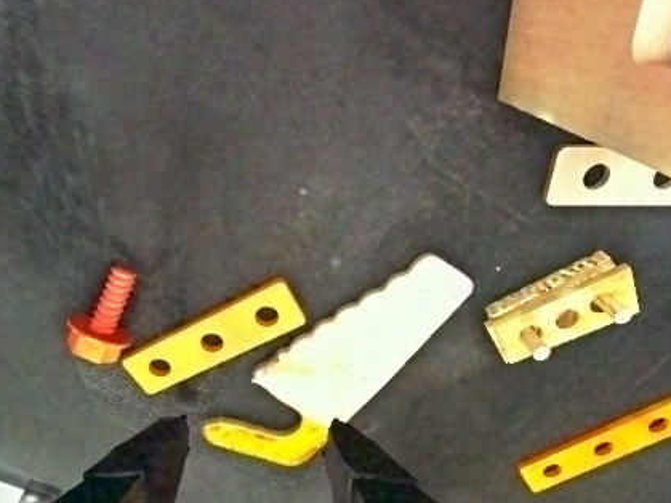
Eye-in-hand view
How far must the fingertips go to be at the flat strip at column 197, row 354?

16.8cm

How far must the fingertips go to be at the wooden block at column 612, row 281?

22.5cm

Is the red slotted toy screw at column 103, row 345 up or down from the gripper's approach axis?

down

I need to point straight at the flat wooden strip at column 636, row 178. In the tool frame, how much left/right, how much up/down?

right 18.2cm, up 5.0cm

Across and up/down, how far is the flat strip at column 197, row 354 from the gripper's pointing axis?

left 4.0cm, down 5.1cm

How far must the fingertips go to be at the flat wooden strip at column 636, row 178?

23.8cm

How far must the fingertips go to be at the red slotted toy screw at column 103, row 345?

15.2cm

